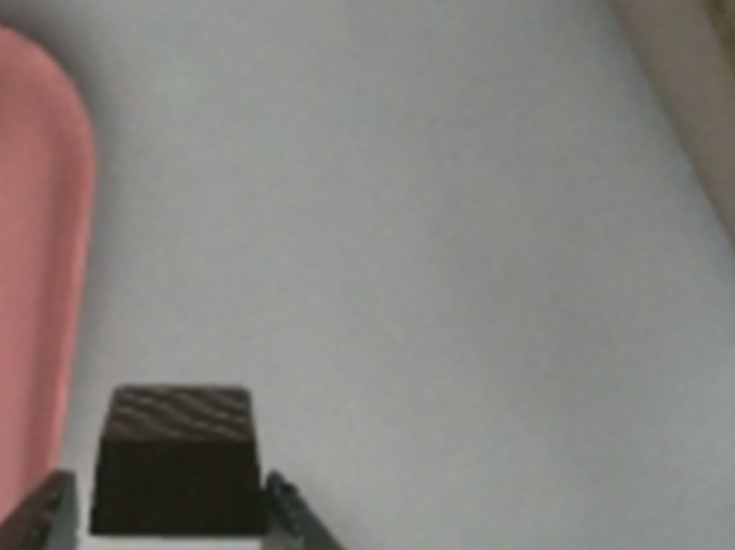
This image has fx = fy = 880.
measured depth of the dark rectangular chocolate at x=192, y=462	0.122 m
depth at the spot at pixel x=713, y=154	0.248 m
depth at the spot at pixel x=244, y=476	0.123 m
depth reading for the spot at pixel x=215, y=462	0.122 m
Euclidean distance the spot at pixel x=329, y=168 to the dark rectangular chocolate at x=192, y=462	0.143 m
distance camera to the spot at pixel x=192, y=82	0.239 m
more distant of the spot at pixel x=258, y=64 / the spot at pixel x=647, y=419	the spot at pixel x=647, y=419
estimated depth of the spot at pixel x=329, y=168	0.253 m
